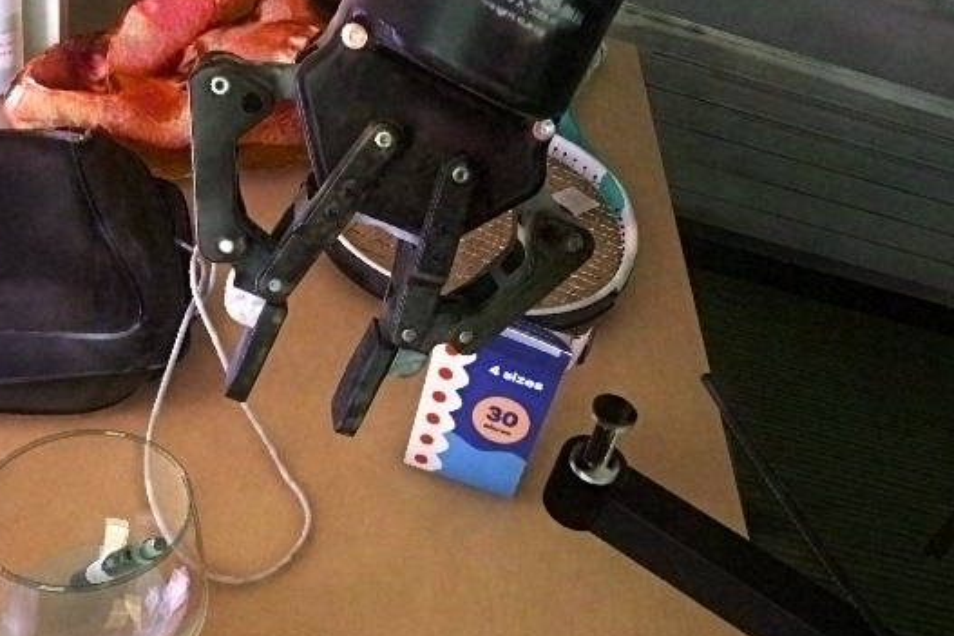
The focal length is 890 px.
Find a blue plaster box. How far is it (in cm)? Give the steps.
Position in the image: (486, 412)
Opposite edges: (429, 371), (548, 411)
Size in pixels = √((548 - 429)² + (411 - 371)²) = 126 px
Actual size ≈ 6.8 cm
Distance from the camera = focal length · actual size / size in pixels = 890 · 6.8 / 126 = 48.0 cm
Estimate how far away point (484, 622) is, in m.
0.455
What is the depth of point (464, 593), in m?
0.465
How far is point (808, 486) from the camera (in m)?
1.820
